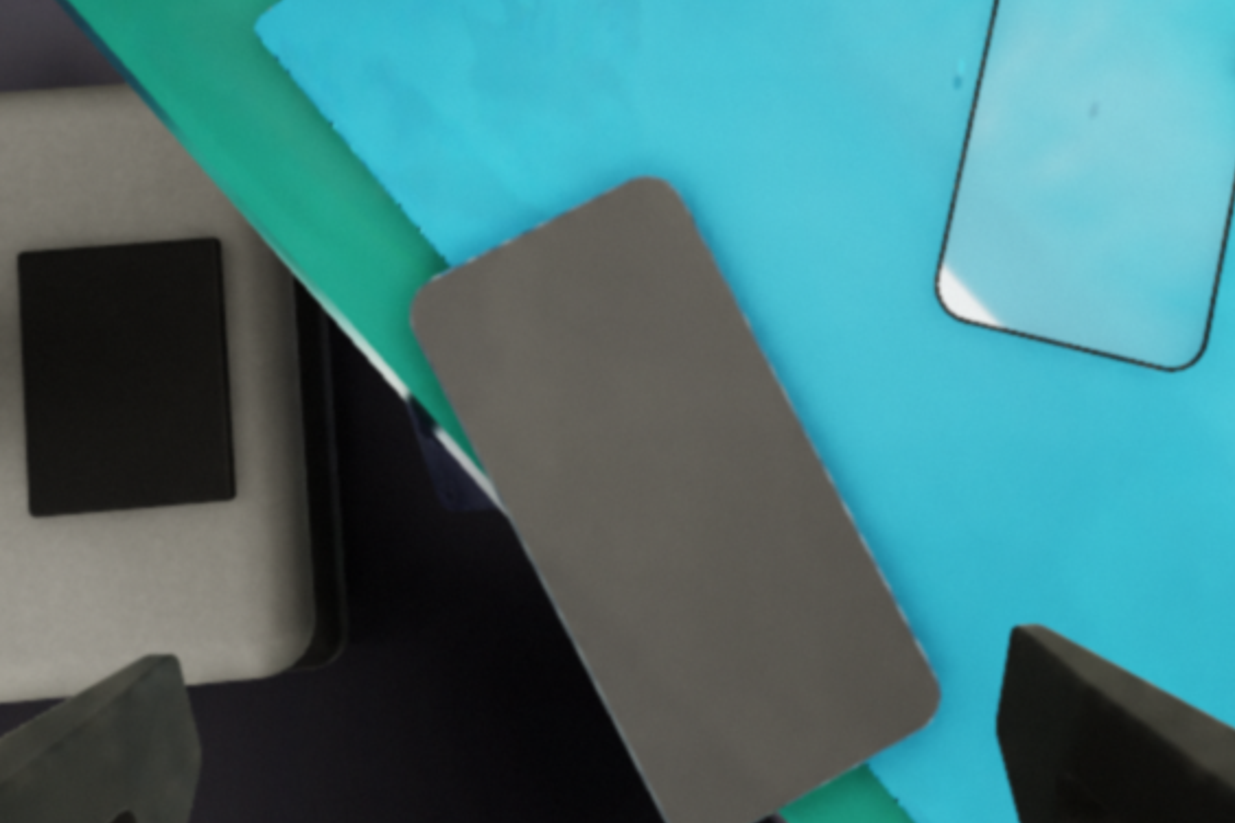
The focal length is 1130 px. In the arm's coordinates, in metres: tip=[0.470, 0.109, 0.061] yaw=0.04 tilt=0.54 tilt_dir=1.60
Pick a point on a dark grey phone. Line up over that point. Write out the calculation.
Dark grey phone: pixel (758, 605)
Spot straight below the gripper: (602, 567)
Error right in the picture ~ 0.037 m
Error up in the picture ~ -0.009 m
Picture right, in the arm's axes = (cos(yaw), sin(yaw)) = (cos(0.04), sin(0.04)) = (0.999, 0.040)
Picture up, in the arm's axes = (-sin(yaw), cos(yaw)) = (-0.040, 0.999)
Move = error right * picture right + error up * picture up = 0.037 * (0.999, 0.040) + (-0.009) * (-0.040, 0.999) = (0.037, -0.008) m
New position = tip + move = (0.470, 0.109) + (0.037, -0.008) = (0.507, 0.101) m
Length of the move = sqrt(0.037**2 + (-0.008)**2) = 0.038 m
Already lined up (within 0.02 m)? 0.038 >= 0.02, so no
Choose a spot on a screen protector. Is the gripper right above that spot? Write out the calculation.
Screen protector: pixel (1082, 36)
Spot straight below the gripper: (602, 567)
Error right in the picture ~ 0.126 m
Error up in the picture ~ 0.132 m
Picture right, in the arm's axes = (cos(yaw), sin(yaw)) = (cos(0.04), sin(0.04)) = (0.999, 0.040)
Picture up, in the arm's axes = (-sin(yaw), cos(yaw)) = (-0.040, 0.999)
Move = error right * picture right + error up * picture up = 0.126 * (0.999, 0.040) + 0.132 * (-0.040, 0.999) = (0.121, 0.137) m
New position = tip + move = (0.470, 0.109) + (0.121, 0.137) = (0.591, 0.246) m
Length of the move = sqrt(0.121**2 + 0.137**2) = 0.183 m
Lined up (within 0.02 m)? 0.183 >= 0.02, so no
